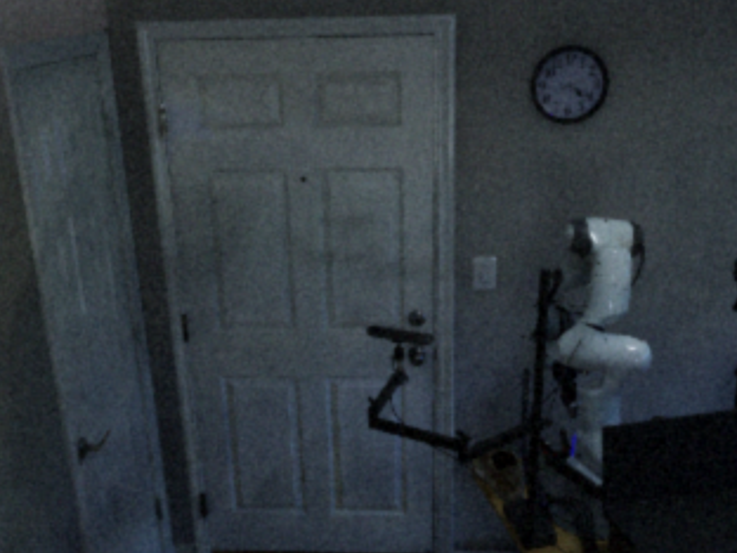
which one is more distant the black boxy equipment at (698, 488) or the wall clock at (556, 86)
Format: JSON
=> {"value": "wall clock"}
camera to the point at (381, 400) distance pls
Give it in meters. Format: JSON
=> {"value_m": 2.12}
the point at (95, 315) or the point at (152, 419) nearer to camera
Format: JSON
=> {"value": "point at (95, 315)"}
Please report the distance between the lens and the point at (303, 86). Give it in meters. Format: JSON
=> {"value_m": 2.93}
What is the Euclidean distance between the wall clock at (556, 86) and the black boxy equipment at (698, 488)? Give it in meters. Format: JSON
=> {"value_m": 1.36}
